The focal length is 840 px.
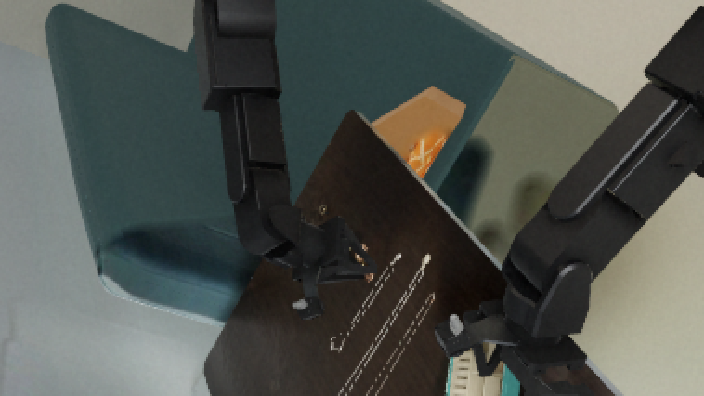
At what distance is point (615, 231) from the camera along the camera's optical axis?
0.807m

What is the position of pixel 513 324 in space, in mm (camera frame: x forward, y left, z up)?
(852, -157, -123)

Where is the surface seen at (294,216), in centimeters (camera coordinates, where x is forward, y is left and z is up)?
(112.3, 7.8, -2.4)

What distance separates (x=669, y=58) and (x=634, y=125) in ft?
0.228

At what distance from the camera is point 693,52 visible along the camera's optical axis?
0.767 m

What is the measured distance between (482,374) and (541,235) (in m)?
0.211

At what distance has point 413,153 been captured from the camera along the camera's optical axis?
1703 millimetres

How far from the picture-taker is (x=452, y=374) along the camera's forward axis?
1.075m

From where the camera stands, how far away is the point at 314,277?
1.139 meters

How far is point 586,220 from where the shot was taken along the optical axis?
0.791 metres

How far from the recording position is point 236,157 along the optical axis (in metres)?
1.128

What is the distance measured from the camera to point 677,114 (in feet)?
2.519

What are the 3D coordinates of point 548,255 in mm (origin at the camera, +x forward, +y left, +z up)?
(804, -181, -52)

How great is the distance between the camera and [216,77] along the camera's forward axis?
1134 millimetres
